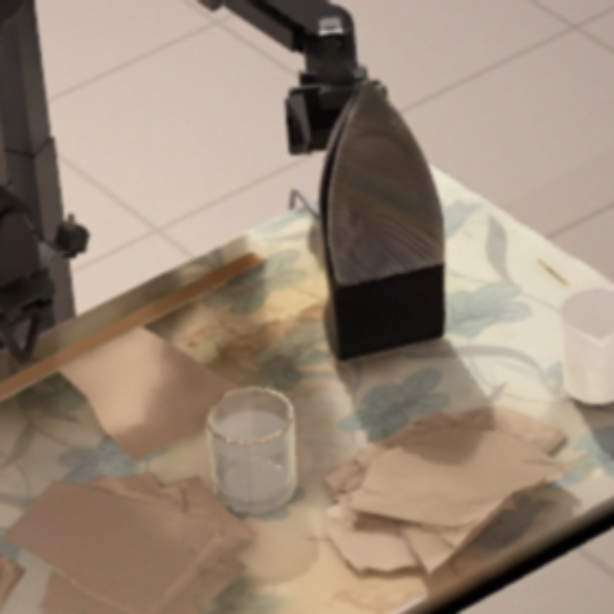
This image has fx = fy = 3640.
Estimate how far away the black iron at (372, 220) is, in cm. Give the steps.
Actual span ≈ 12.9 cm
Edges: (319, 222), (443, 219)
Span in the image = sqrt((443 - 319)^2 + (222 - 219)^2) = 124 px
Depth = focal length * actual span / span in the image = 3640 * 12.9 / 124 = 378.7 cm
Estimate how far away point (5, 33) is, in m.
3.860
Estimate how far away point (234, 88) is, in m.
5.658
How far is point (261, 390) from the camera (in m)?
3.633
